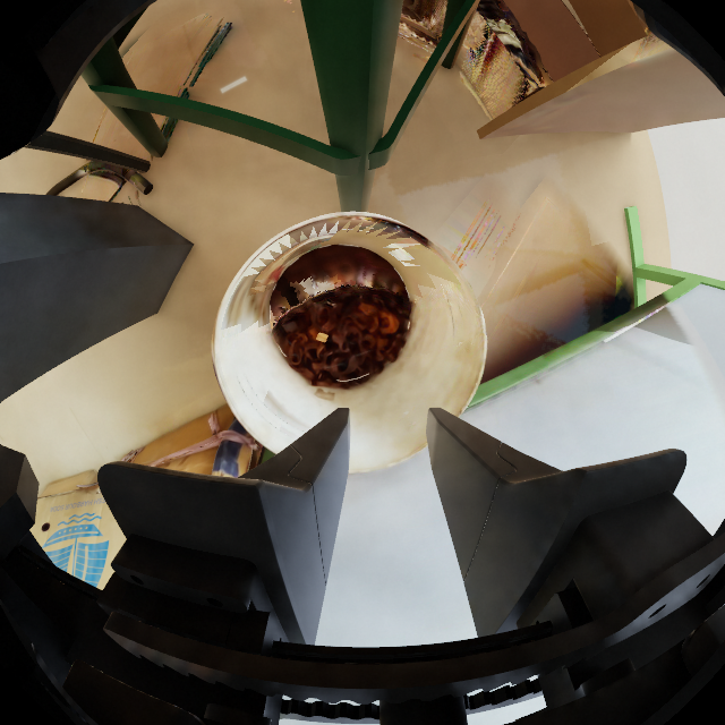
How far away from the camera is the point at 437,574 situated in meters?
0.213

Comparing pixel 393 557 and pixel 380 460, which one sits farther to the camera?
pixel 380 460

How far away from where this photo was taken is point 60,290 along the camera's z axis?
0.640ft

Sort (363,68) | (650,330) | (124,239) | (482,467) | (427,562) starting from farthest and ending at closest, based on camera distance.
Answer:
(650,330)
(124,239)
(427,562)
(363,68)
(482,467)

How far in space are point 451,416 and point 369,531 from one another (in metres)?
0.235

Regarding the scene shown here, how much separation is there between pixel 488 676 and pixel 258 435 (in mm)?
307

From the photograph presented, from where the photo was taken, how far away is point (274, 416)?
349 mm

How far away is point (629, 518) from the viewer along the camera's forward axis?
34 millimetres

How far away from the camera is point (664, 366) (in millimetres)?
280

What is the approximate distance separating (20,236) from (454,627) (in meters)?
0.439

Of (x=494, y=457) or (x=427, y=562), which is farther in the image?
(x=427, y=562)

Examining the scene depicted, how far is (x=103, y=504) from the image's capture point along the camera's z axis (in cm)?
31.3

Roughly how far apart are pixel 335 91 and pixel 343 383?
399mm

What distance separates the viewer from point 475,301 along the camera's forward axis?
27.5cm

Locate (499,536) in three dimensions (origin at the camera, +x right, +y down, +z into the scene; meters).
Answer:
(0.027, 0.035, 0.055)

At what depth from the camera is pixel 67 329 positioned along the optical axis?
235 mm

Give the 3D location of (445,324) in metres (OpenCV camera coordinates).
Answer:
(0.094, -0.043, 0.355)
